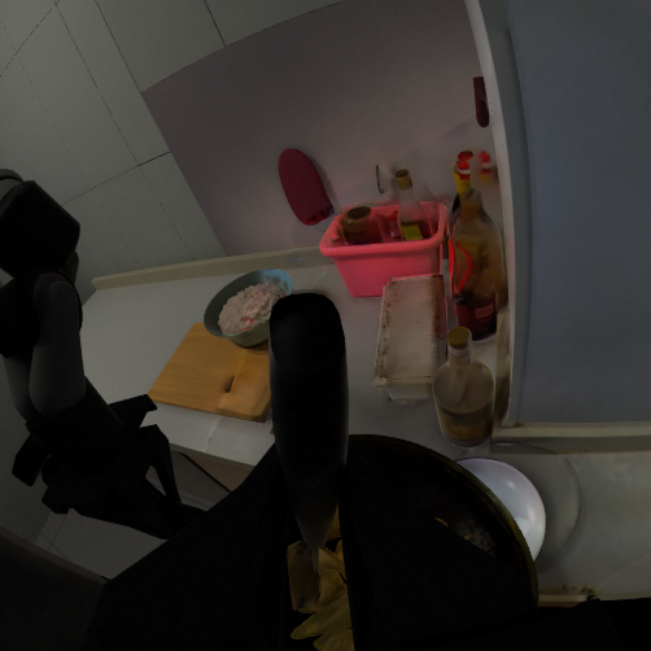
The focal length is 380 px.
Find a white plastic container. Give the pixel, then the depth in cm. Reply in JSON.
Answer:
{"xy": [413, 318], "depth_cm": 68.2}

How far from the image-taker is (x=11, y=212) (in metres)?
0.180

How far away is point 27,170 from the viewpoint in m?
1.139

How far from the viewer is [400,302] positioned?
72.2 centimetres

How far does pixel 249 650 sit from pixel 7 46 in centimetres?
159.6

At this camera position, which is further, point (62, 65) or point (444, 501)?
point (62, 65)

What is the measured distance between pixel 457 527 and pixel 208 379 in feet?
2.003

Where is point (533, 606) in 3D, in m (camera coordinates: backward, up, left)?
(-0.035, -0.037, -0.027)

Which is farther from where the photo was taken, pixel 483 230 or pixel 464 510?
pixel 483 230

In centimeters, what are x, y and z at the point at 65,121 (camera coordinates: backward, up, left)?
(-91.9, 66.3, 84.5)

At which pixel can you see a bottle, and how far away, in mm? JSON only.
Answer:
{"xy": [461, 418], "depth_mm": 486}

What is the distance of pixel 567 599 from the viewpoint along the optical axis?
0.325m

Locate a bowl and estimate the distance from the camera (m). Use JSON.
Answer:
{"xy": [260, 276], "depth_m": 0.910}

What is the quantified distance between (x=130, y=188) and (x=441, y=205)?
0.944 meters

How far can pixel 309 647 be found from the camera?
0.274m

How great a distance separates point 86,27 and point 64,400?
1.084m

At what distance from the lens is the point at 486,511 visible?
16.13 inches

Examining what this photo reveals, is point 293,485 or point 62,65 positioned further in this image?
point 62,65

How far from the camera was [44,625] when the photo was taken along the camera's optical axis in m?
0.292

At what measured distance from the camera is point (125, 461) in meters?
0.216
